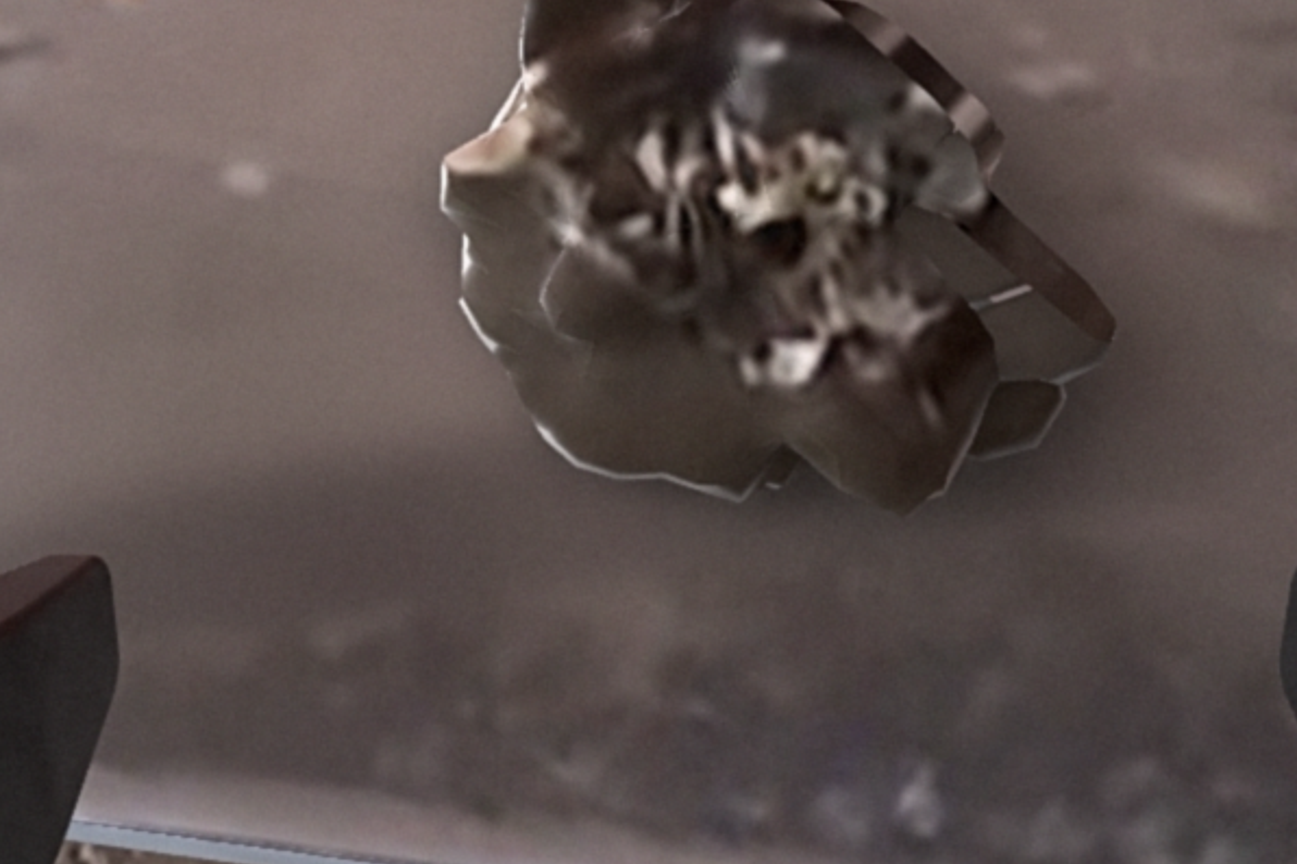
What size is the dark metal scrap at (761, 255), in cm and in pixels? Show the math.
Physical span ~ 10.4 cm
Edge pixels: (491, 125), (1064, 402)
Apparent span = sqrt((1064 - 491)**2 + (402 - 125)**2) = 636 px
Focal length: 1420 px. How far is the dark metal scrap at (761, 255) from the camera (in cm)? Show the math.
Distance = focal length * physical span / apparent span = 1420 * 10.4 / 636 = 23.2 cm
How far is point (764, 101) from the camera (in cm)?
21.6
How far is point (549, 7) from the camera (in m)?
0.235
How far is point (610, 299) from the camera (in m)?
0.225
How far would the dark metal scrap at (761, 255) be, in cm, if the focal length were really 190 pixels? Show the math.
Distance = focal length * physical span / apparent span = 190 * 10.4 / 636 = 3.1 cm
